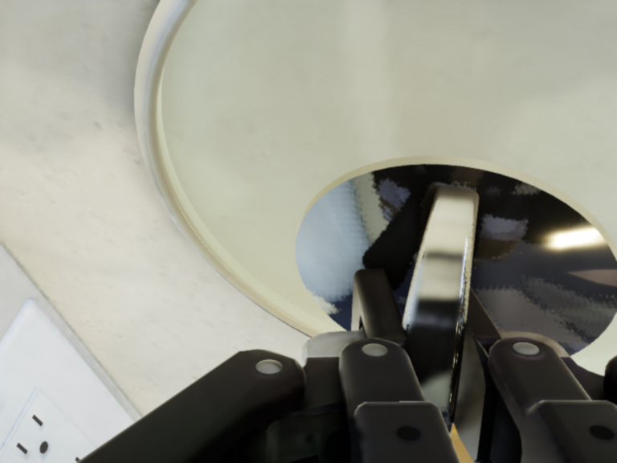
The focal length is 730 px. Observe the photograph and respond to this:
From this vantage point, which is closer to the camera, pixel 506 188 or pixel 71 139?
pixel 506 188

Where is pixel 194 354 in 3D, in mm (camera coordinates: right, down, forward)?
(-49, 53, 314)

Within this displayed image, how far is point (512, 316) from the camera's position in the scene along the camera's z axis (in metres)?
0.17

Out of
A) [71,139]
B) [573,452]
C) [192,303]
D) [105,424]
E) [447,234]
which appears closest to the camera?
[573,452]

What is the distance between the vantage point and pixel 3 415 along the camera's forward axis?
285 millimetres

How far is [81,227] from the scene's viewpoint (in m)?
0.26

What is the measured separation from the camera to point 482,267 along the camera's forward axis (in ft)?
0.51

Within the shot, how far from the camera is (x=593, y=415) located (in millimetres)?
99

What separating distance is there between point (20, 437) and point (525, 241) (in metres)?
0.23

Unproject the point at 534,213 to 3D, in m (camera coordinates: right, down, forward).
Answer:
(0.045, -0.004, 0.143)

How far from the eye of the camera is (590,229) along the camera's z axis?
0.14 m

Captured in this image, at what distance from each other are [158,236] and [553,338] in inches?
5.44

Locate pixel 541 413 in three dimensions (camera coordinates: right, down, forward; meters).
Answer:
(0.032, 0.025, 0.101)

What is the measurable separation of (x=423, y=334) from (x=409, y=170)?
0.03 m

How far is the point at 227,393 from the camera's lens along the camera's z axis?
0.11 metres

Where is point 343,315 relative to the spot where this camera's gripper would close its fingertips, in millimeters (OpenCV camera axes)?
(-13, 4, 19)

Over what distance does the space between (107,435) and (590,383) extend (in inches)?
10.93

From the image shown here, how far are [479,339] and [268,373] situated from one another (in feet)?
0.14

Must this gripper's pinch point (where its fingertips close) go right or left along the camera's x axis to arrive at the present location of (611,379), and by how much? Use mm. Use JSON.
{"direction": "right", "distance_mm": 28}

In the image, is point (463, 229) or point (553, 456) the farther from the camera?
point (463, 229)

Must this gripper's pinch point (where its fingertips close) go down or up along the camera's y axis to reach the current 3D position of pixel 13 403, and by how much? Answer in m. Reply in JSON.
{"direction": "down", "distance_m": 0.050}

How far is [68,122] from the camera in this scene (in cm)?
21.8

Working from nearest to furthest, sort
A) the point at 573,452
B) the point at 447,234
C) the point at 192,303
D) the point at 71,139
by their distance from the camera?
1. the point at 573,452
2. the point at 447,234
3. the point at 71,139
4. the point at 192,303

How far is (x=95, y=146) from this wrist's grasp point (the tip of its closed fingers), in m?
0.11

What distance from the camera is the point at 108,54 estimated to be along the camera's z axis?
19.2 cm

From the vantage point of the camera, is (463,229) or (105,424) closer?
(463,229)
